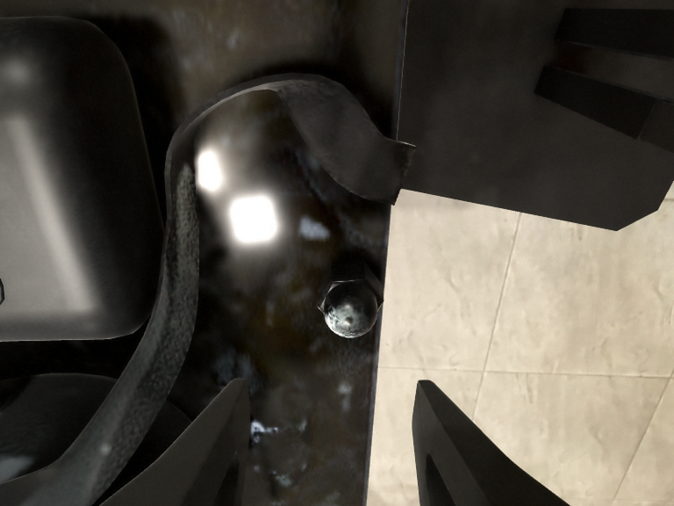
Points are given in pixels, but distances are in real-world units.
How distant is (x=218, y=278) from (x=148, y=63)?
0.067 m

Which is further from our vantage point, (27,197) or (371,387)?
(371,387)

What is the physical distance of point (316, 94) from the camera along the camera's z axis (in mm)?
122

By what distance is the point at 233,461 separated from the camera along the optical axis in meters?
0.094

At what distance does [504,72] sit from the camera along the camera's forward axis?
885mm

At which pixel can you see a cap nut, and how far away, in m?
(356, 286), 0.144 m

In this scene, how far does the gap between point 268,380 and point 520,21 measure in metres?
0.877

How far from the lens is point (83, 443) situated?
11.4 cm

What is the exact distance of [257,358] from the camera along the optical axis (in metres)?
0.175

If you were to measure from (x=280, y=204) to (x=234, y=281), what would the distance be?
32 millimetres

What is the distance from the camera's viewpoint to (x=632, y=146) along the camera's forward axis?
0.946m

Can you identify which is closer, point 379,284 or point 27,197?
point 27,197

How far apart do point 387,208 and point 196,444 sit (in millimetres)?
93

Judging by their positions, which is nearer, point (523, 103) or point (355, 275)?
point (355, 275)

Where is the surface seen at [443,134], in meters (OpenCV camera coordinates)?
(0.206, -0.228, 0.937)

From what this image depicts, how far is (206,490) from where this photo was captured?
0.072 metres

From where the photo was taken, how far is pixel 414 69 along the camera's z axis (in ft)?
2.898

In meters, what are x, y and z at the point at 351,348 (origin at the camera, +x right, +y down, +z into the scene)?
(0.005, 0.034, 0.173)
